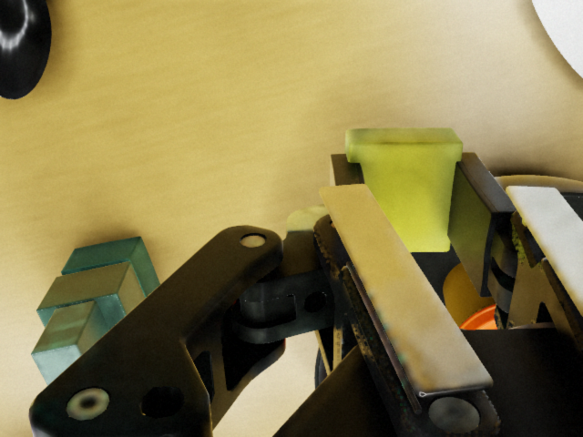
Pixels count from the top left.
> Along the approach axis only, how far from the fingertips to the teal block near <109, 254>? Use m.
0.104 m.
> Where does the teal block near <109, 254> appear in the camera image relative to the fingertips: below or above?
Below.
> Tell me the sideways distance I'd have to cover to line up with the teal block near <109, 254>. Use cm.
Left by 11.2 cm.
